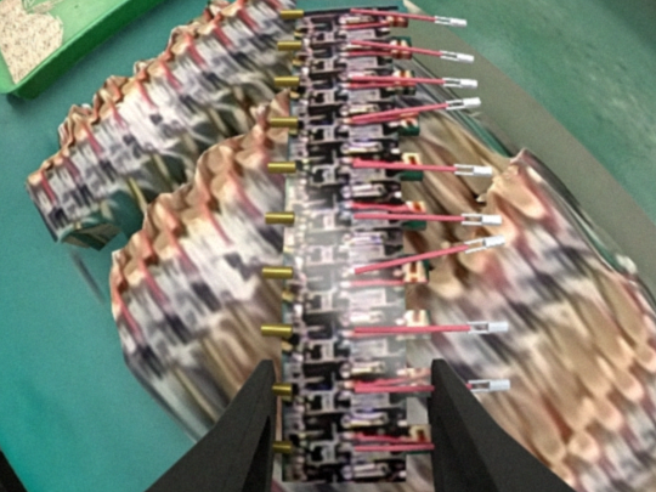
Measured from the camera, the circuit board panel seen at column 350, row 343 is 11.8 centimetres away.
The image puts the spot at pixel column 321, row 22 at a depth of 14.8 centimetres.
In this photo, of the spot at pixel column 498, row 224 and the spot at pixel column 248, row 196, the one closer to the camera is the spot at pixel column 498, row 224.
